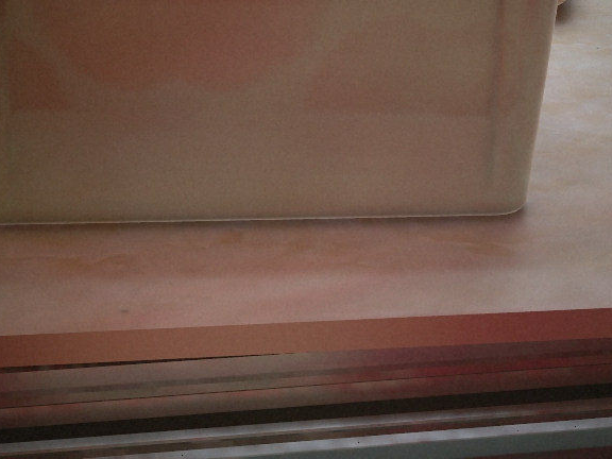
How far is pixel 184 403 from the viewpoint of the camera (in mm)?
754

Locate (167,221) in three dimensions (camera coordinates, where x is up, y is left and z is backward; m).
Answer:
(0.004, 0.074, -0.851)

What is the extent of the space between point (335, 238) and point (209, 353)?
0.122m

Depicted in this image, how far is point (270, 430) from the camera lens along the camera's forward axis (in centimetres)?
74.9

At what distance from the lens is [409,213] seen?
85.7 cm

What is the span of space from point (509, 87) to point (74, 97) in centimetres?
22.4

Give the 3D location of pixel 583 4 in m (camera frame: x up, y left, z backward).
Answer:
(0.182, -0.225, -1.288)

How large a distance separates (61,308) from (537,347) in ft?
0.757

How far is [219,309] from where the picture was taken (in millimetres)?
755

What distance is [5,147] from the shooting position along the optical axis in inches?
32.29

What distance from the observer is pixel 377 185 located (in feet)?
2.786

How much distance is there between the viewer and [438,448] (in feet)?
2.438

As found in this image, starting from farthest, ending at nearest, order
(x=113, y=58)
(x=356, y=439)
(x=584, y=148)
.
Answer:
(x=584, y=148), (x=113, y=58), (x=356, y=439)

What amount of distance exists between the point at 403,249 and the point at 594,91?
308mm

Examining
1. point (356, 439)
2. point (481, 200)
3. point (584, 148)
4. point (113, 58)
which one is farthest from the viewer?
point (584, 148)

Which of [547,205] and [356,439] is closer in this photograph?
[356,439]

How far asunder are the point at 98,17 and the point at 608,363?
30.6cm

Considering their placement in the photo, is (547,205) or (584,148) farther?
(584,148)

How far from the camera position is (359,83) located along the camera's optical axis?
2.695 ft

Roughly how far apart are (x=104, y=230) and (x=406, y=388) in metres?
0.186

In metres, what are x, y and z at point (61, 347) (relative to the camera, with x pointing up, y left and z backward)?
(-0.054, 0.112, -0.733)

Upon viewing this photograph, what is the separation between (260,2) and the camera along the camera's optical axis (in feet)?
2.612

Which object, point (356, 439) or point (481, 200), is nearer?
point (356, 439)
